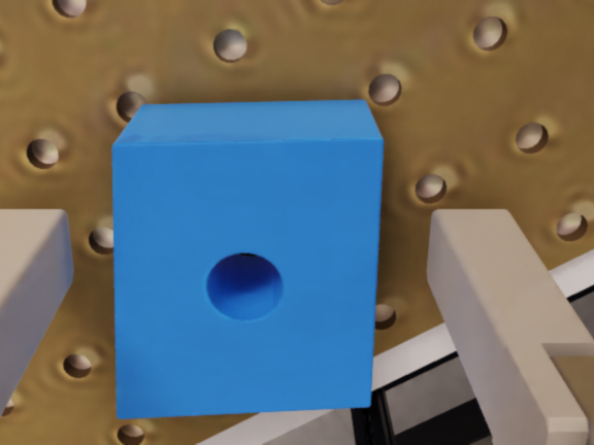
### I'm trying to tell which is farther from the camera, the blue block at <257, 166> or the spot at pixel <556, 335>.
The blue block at <257, 166>.

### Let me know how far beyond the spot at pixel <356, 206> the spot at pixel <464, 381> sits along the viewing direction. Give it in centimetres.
123.7 cm.

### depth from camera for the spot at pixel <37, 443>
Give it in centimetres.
20.6 cm.

